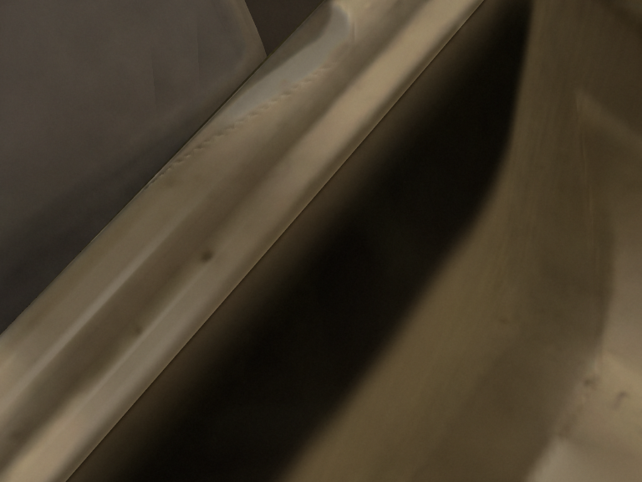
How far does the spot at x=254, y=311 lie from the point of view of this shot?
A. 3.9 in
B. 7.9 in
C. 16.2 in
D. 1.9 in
B.
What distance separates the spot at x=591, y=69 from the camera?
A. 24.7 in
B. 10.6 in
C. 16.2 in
B.
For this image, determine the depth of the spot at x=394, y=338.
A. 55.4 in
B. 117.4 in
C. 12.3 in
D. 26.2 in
C.
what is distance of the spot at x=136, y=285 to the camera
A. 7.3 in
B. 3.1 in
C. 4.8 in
A.
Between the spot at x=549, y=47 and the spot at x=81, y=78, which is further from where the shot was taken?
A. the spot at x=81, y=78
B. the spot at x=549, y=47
B.
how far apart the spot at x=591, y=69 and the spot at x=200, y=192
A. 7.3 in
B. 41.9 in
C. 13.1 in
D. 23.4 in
A.
